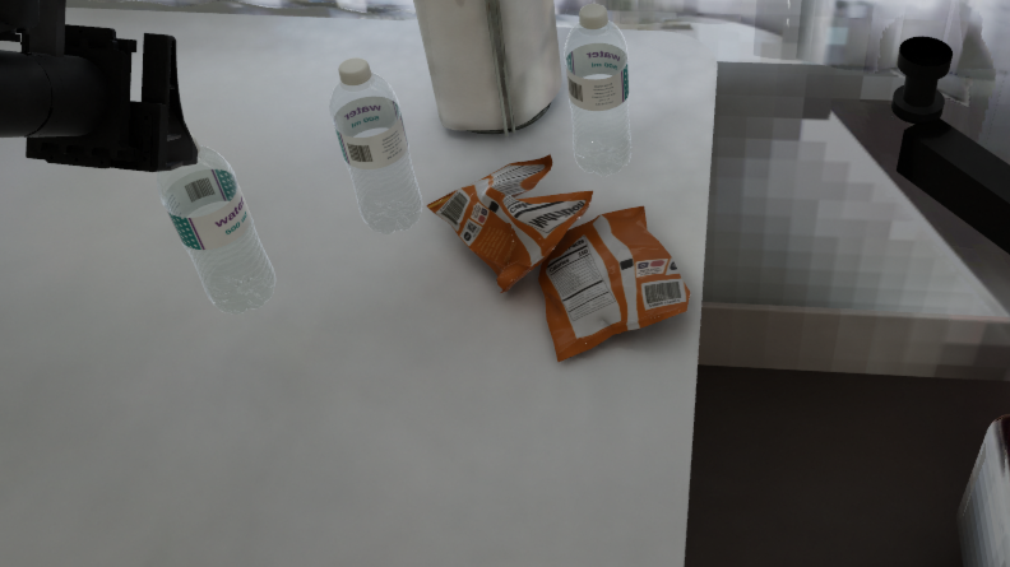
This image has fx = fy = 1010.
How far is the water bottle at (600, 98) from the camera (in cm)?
104.4
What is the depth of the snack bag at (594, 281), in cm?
97.1
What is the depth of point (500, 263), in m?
0.990
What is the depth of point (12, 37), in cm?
63.7
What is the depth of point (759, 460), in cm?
174.4
